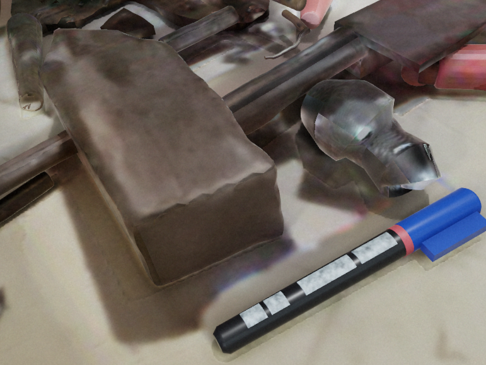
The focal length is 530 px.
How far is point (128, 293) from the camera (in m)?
0.284
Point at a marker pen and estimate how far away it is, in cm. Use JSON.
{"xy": [311, 297], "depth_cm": 25.3}
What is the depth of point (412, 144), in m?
0.273
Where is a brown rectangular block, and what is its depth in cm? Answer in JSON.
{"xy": [194, 173], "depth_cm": 25.5}
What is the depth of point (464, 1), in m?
0.342
